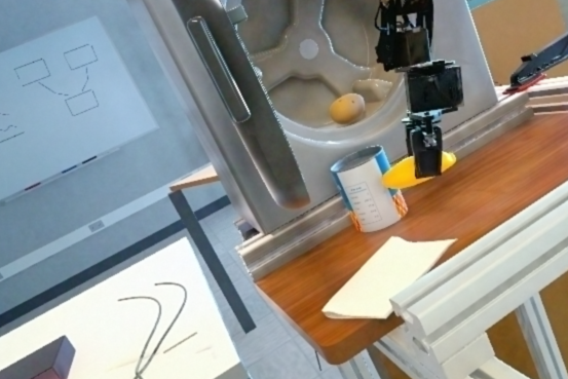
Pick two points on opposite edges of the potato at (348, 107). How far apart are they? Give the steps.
Physical span ≈ 5.4 cm
Opposite edges: (331, 119), (363, 98)
Span in pixels = √((363 − 331)² + (119 − 98)²) = 38 px
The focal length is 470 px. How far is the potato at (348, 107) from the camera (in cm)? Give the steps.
Depth = focal length × physical span ÷ span in pixels = 470 × 5.4 ÷ 38 = 66.8 cm
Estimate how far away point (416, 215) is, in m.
0.526
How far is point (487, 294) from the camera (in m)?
0.316
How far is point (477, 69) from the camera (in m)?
0.635
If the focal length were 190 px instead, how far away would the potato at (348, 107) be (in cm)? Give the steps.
Depth = focal length × physical span ÷ span in pixels = 190 × 5.4 ÷ 38 = 27.0 cm
